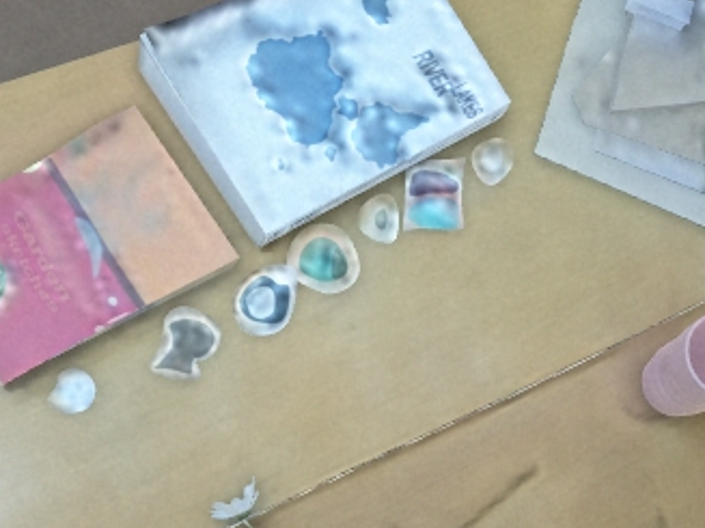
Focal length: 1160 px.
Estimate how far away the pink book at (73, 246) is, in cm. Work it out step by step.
Physical span ≈ 15.4 cm
Edges: (30, 167), (116, 324)
Span in the image = √((116 − 30)² + (324 − 167)²) = 179 px
Depth = focal length × physical span / span in the image = 1160 × 15.4 / 179 = 99.8 cm
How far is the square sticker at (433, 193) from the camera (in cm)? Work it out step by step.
Physical span ≈ 6.8 cm
Edges: (433, 228), (435, 159)
Span in the image = √((435 − 433)² + (228 − 159)²) = 69 px
Depth = focal length × physical span / span in the image = 1160 × 6.8 / 69 = 114.3 cm
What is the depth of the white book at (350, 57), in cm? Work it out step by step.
Physical span ≈ 28.6 cm
Edges: (189, 144), (450, 4)
Span in the image = √((450 − 189)² + (144 − 4)²) = 296 px
Depth = focal length × physical span / span in the image = 1160 × 28.6 / 296 = 112.1 cm
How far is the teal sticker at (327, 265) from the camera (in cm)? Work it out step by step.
Physical span ≈ 6.7 cm
Edges: (304, 228), (343, 290)
Span in the image = √((343 − 304)² + (290 − 228)²) = 73 px
Depth = focal length × physical span / span in the image = 1160 × 6.7 / 73 = 106.5 cm
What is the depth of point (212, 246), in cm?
100.2
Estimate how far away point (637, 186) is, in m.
1.133
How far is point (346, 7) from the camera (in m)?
1.075
